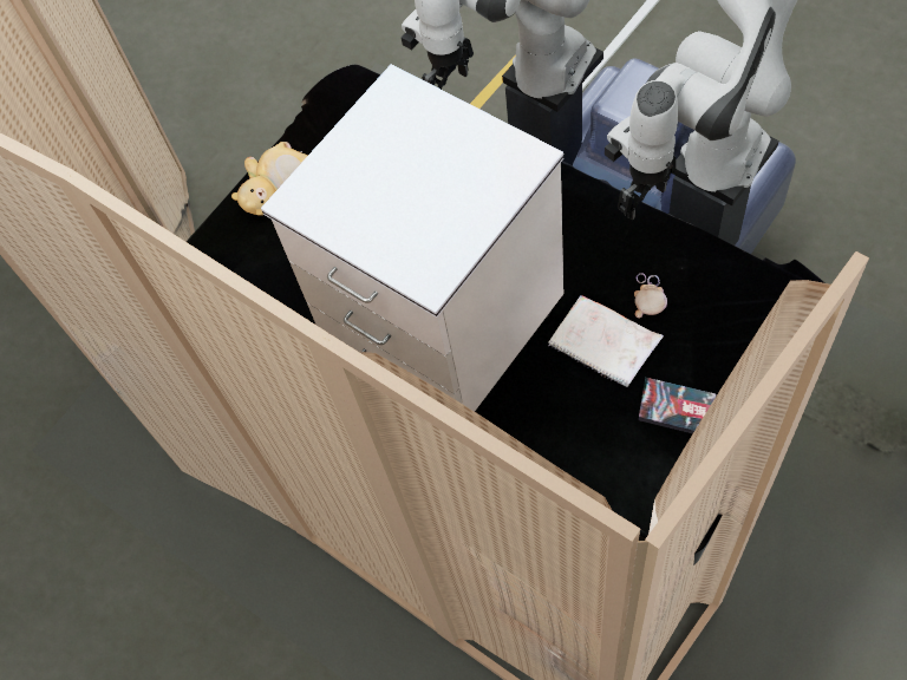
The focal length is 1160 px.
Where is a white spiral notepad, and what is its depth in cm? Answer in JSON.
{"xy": [588, 321], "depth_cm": 259.1}
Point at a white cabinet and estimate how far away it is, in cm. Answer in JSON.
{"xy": [429, 236], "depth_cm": 205.8}
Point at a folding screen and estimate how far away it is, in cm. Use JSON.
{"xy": [374, 439], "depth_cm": 178.3}
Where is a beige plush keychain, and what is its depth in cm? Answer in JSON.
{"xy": [648, 293], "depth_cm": 257.0}
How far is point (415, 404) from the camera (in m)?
1.476
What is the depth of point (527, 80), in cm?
285.8
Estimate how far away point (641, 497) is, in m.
2.400
